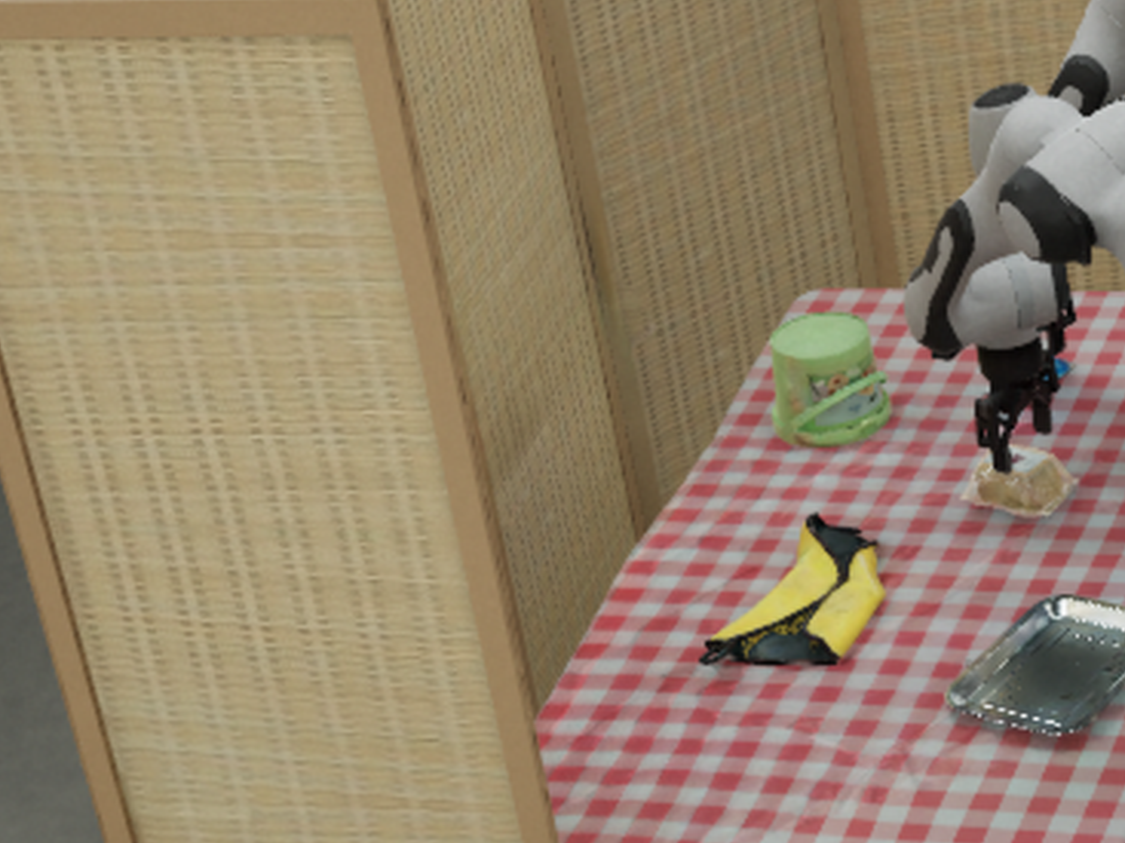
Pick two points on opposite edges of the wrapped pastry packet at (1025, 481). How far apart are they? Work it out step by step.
Actual span ~ 11.9 cm
Edge pixels: (975, 469), (1072, 493)
Span in pixels = sqrt((1072 - 975)**2 + (493 - 469)**2) = 100 px
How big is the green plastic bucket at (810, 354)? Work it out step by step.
Actual span ~ 12.7 cm
Edge pixels: (773, 376), (876, 367)
Span in pixels = sqrt((876 - 773)**2 + (376 - 367)**2) = 103 px
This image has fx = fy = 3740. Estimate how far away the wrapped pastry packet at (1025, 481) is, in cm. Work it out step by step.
Depth = focal length * actual span / span in pixels = 3740 * 11.9 / 100 = 445.1 cm
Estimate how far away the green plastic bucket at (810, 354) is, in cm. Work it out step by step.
Depth = focal length * actual span / span in pixels = 3740 * 12.7 / 103 = 461.1 cm
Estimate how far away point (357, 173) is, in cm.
335.1
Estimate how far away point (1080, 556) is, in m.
4.305
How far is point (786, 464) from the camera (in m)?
4.580
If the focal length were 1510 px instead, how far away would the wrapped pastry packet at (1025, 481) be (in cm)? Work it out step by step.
Depth = focal length * actual span / span in pixels = 1510 * 11.9 / 100 = 179.7 cm
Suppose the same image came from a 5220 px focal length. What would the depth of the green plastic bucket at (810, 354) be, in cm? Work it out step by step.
Depth = focal length * actual span / span in pixels = 5220 * 12.7 / 103 = 643.6 cm
